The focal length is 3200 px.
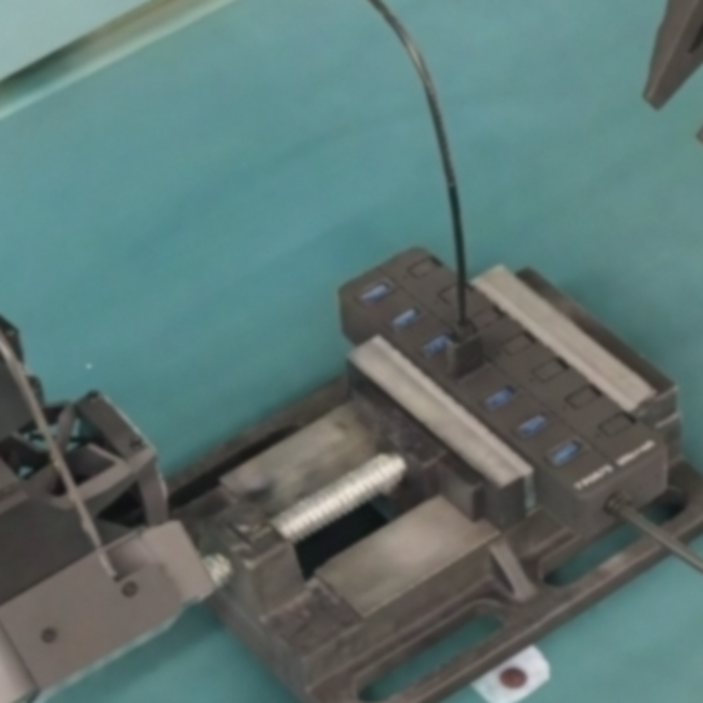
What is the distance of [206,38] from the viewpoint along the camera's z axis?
154.7 centimetres

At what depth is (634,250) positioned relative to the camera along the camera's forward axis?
4.639ft

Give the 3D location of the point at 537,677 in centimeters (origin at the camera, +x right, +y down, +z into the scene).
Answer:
(7.2, 12.7, 124.3)

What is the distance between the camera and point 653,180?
1.446 m

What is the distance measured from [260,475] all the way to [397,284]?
103 mm

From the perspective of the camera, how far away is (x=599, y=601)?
1.267 meters

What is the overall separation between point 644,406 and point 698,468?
0.058 m

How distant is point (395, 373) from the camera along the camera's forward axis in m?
1.291

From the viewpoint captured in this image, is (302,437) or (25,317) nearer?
(302,437)

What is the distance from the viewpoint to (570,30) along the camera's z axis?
152.8 cm

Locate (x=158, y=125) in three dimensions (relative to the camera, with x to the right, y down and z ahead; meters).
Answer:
(-0.091, -0.106, 1.504)

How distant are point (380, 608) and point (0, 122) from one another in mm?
391

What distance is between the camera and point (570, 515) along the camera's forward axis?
1.242 meters

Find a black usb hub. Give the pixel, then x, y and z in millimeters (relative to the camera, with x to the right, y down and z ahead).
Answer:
[412,302], at (25, -20, 1320)

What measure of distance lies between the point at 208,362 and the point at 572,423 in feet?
0.643

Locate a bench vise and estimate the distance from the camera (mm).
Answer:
(302, 471), 1292 mm

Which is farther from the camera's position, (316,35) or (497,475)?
(316,35)

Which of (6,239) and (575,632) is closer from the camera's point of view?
(575,632)

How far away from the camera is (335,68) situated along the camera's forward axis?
1.523 meters
